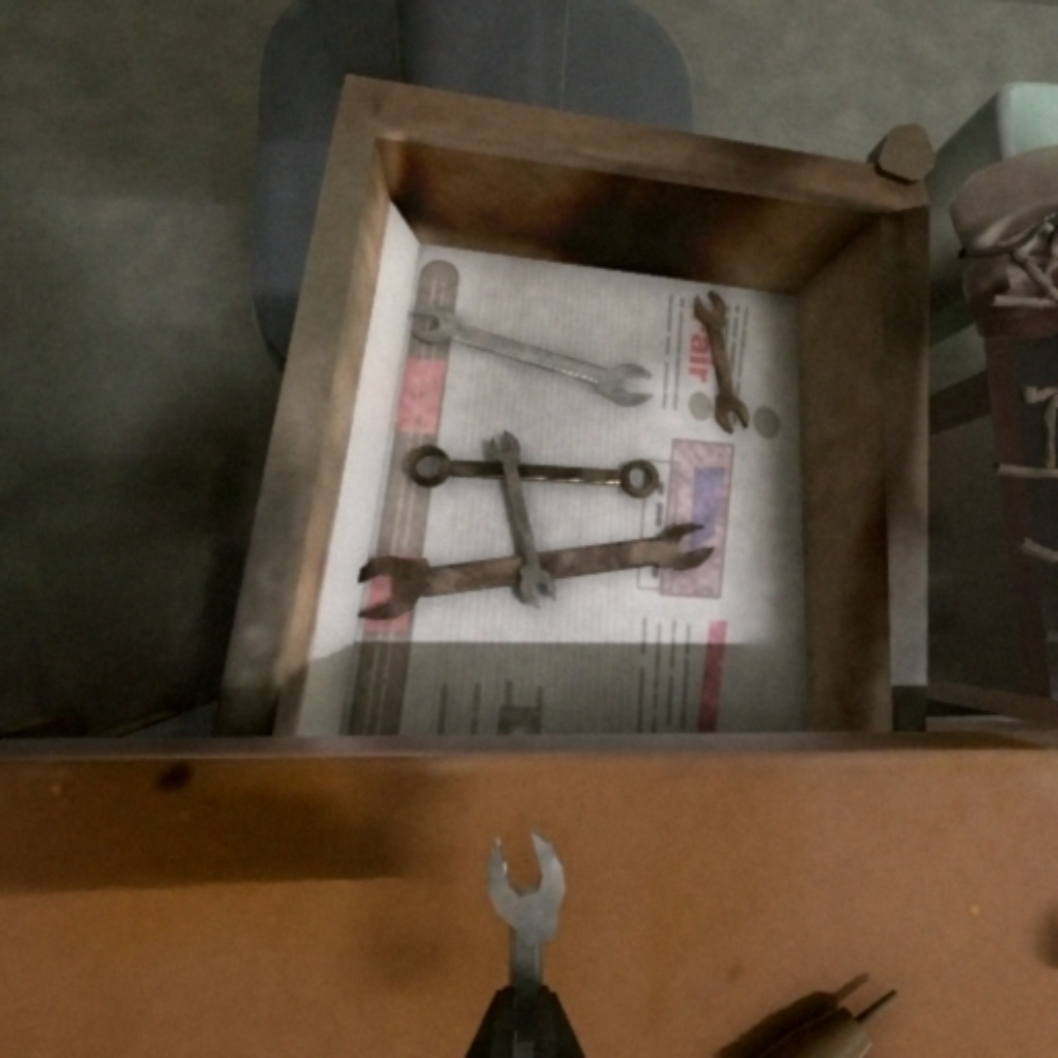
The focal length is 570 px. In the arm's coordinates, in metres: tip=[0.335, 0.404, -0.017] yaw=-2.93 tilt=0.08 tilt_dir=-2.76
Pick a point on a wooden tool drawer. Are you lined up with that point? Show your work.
Wooden tool drawer: pixel (503, 180)
Where the gripper would land: (514, 886)
Offset right in the picture ≈ -0.003 m
Offset up in the picture ≈ 0.273 m
Picture right, in the arm's axes = (cos(yaw), sin(yaw)) = (cos(-2.93), sin(-2.93)) = (-0.978, -0.210)
Picture up, in the arm's axes = (-sin(yaw), cos(yaw)) = (0.210, -0.978)
Move = offset right × picture right + offset up × picture up = -0.003 × (-0.978, -0.210) + 0.273 × (0.210, -0.978) = (0.060, -0.266) m
Goal = tip + move = (0.335, 0.404) + (0.060, -0.266) = (0.395, 0.138) m
Length of the move = √(0.060² + (-0.266)²) = 0.273 m
Lined up (within 0.02 m)? 0.273 ≥ 0.02, so no
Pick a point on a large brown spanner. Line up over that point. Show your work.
Large brown spanner: pixel (424, 581)
Where the gripper would land: (514, 886)
Offset right in the picture ≈ -0.039 m
Offset up in the picture ≈ 0.088 m
Picture right, in the arm's axes = (cos(yaw), sin(yaw)) = (cos(-2.93), sin(-2.93)) = (-0.978, -0.210)
Picture up, in the arm's axes = (-sin(yaw), cos(yaw)) = (0.210, -0.978)
Move = offset right × picture right + offset up × picture up = -0.039 × (-0.978, -0.210) + 0.088 × (0.210, -0.978) = (0.057, -0.078) m
Goal = tip + move = (0.335, 0.404) + (0.057, -0.078) = (0.392, 0.326) m
Length of the move = √(0.057² + (-0.078)²) = 0.097 m
Lined up before the move (within 0.02 m)? 0.097 ≥ 0.02, so no
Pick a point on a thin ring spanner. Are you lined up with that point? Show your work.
Thin ring spanner: pixel (612, 478)
Where the gripper would land: (514, 886)
Offset right in the picture ≈ 0.057 m
Offset up in the picture ≈ 0.143 m
Picture right, in the arm's axes = (cos(yaw), sin(yaw)) = (cos(-2.93), sin(-2.93)) = (-0.978, -0.210)
Picture up, in the arm's axes = (-sin(yaw), cos(yaw)) = (0.210, -0.978)
Move = offset right × picture right + offset up × picture up = 0.057 × (-0.978, -0.210) + 0.143 × (0.210, -0.978) = (-0.026, -0.152) m
Goal = tip + move = (0.335, 0.404) + (-0.026, -0.152) = (0.309, 0.252) m
Length of the move = √((-0.026)² + (-0.152)²) = 0.154 m
Lined up (within 0.02 m)? 0.154 ≥ 0.02, so no
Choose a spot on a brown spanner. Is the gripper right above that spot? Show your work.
Brown spanner: pixel (716, 341)
Where the gripper would land: (514, 886)
Offset right in the picture ≈ 0.118 m
Offset up in the picture ≈ 0.223 m
Picture right, in the arm's axes = (cos(yaw), sin(yaw)) = (cos(-2.93), sin(-2.93)) = (-0.978, -0.210)
Picture up, in the arm's axes = (-sin(yaw), cos(yaw)) = (0.210, -0.978)
Move = offset right × picture right + offset up × picture up = 0.118 × (-0.978, -0.210) + 0.223 × (0.210, -0.978) = (-0.069, -0.243) m
Goal = tip + move = (0.335, 0.404) + (-0.069, -0.243) = (0.266, 0.161) m
Length of the move = √((-0.069)² + (-0.243)²) = 0.253 m
Lined up (within 0.02 m)? 0.253 ≥ 0.02, so no
